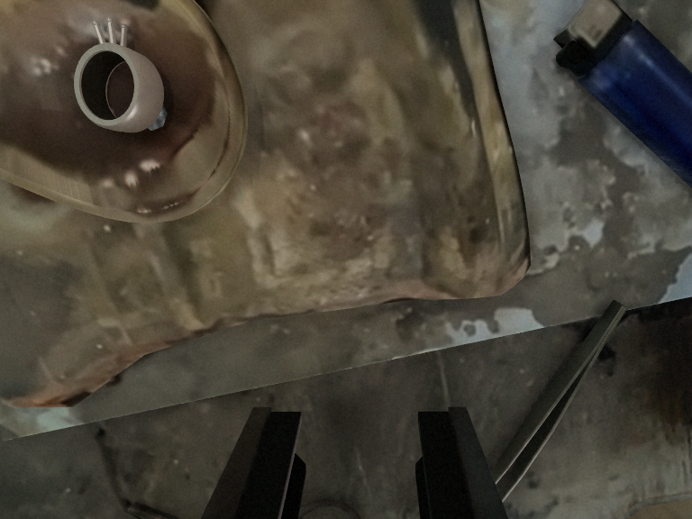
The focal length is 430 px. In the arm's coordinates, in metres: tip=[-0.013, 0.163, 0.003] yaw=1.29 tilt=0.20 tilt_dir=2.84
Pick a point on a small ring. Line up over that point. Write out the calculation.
Small ring: pixel (94, 59)
Where the gripper would land: (364, 346)
Gap right in the image ~ -0.073 m
Gap up in the image ~ 0.099 m
Image right, in the arm's axes = (cos(yaw), sin(yaw)) = (cos(1.29), sin(1.29)) = (0.277, 0.961)
Image up, in the arm's axes = (-sin(yaw), cos(yaw)) = (-0.961, 0.277)
Move = gap right * image right + gap up * image up = -0.073 * (0.277, 0.961) + 0.099 * (-0.961, 0.277) = (-0.115, -0.043) m
New position = tip + move = (-0.013, 0.163) + (-0.115, -0.043) = (-0.128, 0.120) m
Length of the move = sqrt((-0.115)**2 + (-0.043)**2) = 0.123 m
Lined up before the move (within 0.02 m)? 0.123 >= 0.02, so no
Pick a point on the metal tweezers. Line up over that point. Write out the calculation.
Metal tweezers: pixel (566, 389)
Where the gripper would land: (364, 346)
Gap right in the image ~ 0.080 m
Gap up in the image ~ -0.017 m
Image right, in the arm's axes = (cos(yaw), sin(yaw)) = (cos(1.29), sin(1.29)) = (0.277, 0.961)
Image up, in the arm's axes = (-sin(yaw), cos(yaw)) = (-0.961, 0.277)
Move = gap right * image right + gap up * image up = 0.080 * (0.277, 0.961) + (-0.017) * (-0.961, 0.277) = (0.038, 0.072) m
New position = tip + move = (-0.013, 0.163) + (0.038, 0.072) = (0.025, 0.235) m
Length of the move = sqrt(0.038**2 + 0.072**2) = 0.081 m
Lined up before the move (within 0.02 m)? 0.081 >= 0.02, so no
